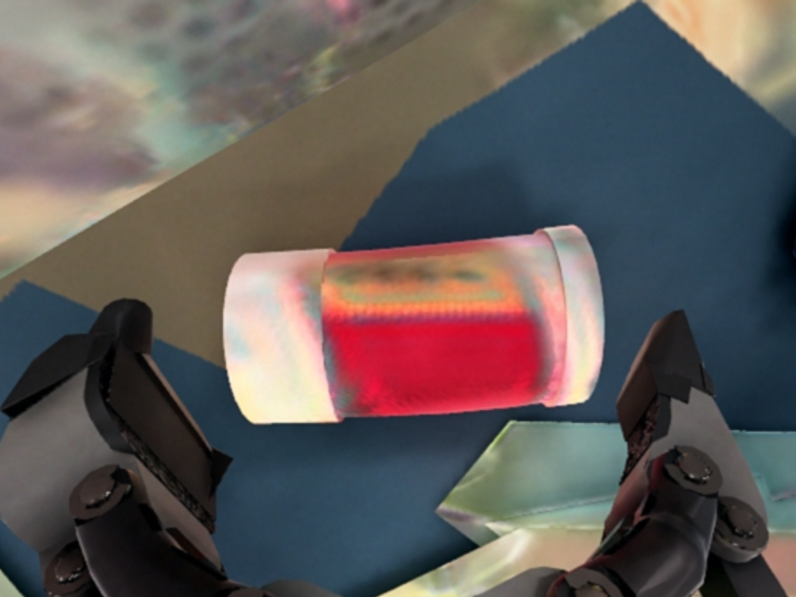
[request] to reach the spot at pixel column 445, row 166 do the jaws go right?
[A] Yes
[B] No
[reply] A
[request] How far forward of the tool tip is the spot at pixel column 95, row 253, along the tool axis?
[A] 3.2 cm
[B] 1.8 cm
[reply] A
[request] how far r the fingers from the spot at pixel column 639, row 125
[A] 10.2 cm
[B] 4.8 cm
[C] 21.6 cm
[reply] A
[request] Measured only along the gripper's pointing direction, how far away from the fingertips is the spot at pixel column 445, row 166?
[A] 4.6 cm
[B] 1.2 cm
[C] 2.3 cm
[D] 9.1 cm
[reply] A
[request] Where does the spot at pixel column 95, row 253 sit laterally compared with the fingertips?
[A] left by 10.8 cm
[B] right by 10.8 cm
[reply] A
